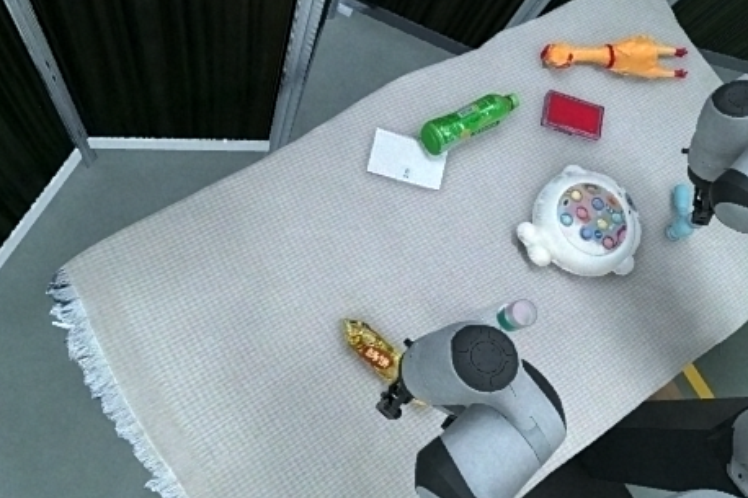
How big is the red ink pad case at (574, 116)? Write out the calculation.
Physical size ≈ 13.0 cm
Edge pixels: (542, 106), (602, 125)
Apparent size = √((602 − 542)² + (125 − 106)²) = 63 px
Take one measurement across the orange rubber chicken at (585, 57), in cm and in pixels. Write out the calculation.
Physical size ≈ 24.1 cm
Edge pixels: (540, 57), (656, 57)
Apparent size = 656 − 540 = 116 px
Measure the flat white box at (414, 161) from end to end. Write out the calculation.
Physical size ≈ 14.6 cm
Edge pixels: (370, 149), (443, 169)
Apparent size = √((443 − 370)² + (169 − 149)²) = 76 px
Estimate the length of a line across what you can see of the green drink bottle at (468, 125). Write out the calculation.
Physical size ≈ 6.1 cm
Edge pixels: (460, 108), (474, 137)
Apparent size = √((474 − 460)² + (137 − 108)²) = 32 px
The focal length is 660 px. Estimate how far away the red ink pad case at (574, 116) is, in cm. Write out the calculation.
Distance = focal length × physical size / apparent size = 660 × 13.0 / 63 = 136.2 cm
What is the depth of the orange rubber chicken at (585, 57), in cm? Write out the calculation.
Distance = focal length × physical size / apparent size = 660 × 24.1 / 116 = 137.1 cm
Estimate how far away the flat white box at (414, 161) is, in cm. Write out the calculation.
Distance = focal length × physical size / apparent size = 660 × 14.6 / 76 = 126.8 cm
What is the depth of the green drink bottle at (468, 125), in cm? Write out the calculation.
Distance = focal length × physical size / apparent size = 660 × 6.1 / 32 = 125.8 cm
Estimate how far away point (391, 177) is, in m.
1.25
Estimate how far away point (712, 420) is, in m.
1.26
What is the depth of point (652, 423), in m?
1.41
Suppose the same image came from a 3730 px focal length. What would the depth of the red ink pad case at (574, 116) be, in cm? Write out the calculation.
Distance = focal length × physical size / apparent size = 3730 × 13.0 / 63 = 769.7 cm
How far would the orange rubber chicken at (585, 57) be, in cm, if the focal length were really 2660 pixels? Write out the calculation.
Distance = focal length × physical size / apparent size = 2660 × 24.1 / 116 = 552.6 cm
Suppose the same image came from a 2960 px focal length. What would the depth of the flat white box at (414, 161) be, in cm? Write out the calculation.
Distance = focal length × physical size / apparent size = 2960 × 14.6 / 76 = 568.6 cm
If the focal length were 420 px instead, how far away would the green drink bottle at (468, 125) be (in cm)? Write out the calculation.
Distance = focal length × physical size / apparent size = 420 × 6.1 / 32 = 80.1 cm
